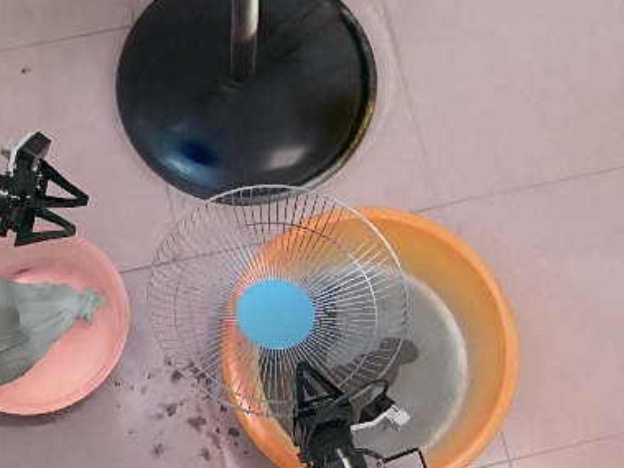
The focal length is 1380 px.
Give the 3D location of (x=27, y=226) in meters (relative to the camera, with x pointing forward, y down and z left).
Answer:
(1.900, -0.011, 0.388)

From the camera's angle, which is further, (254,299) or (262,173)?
(262,173)

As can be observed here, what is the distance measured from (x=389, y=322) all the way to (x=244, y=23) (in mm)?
487

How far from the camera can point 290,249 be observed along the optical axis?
199.3 cm

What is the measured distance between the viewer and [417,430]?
6.546 feet

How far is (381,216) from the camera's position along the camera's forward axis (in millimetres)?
1997

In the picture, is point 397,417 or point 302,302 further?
point 302,302

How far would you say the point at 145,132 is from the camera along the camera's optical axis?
211.9 cm

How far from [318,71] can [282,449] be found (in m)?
0.603

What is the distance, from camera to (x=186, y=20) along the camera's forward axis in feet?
7.104

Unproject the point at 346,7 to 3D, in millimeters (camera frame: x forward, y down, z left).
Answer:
(2213, -366, -56)

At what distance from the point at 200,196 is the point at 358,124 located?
269 millimetres

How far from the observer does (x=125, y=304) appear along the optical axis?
6.522 feet

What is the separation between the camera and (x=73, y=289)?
202.7cm

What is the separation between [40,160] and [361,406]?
1.889 feet

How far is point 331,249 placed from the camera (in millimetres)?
2044
